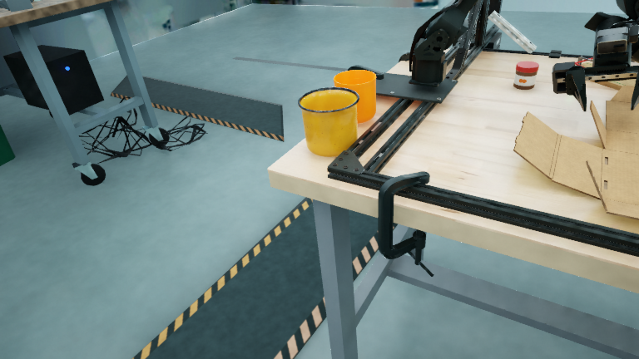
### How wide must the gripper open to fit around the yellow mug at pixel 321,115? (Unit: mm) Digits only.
97

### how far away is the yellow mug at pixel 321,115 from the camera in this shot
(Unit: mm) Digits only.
703

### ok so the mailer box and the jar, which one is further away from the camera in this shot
jar

